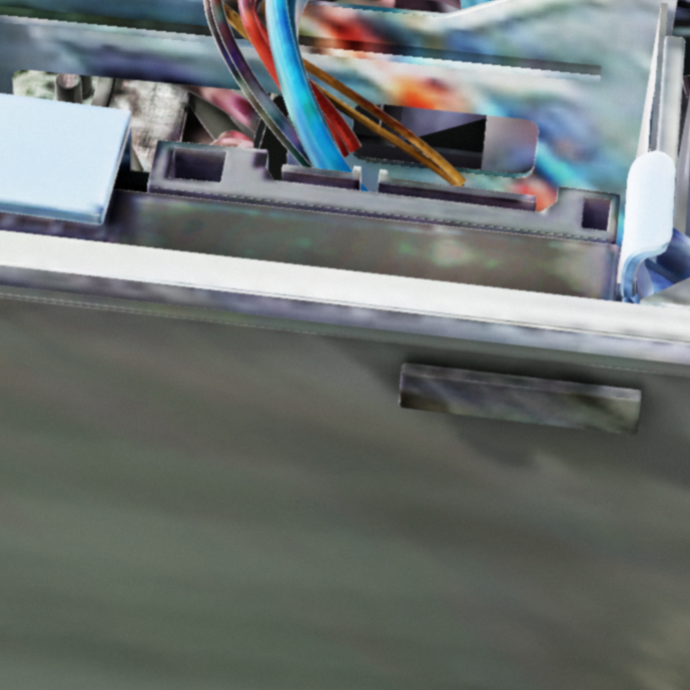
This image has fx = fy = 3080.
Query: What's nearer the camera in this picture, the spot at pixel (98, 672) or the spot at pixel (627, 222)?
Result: spot at pixel (627, 222)
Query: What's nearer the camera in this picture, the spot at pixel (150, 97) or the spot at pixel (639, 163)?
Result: spot at pixel (639, 163)
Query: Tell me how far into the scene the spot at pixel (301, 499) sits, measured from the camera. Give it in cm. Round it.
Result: 43
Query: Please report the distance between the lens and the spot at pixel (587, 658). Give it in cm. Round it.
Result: 45
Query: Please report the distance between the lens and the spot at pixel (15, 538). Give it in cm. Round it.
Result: 44
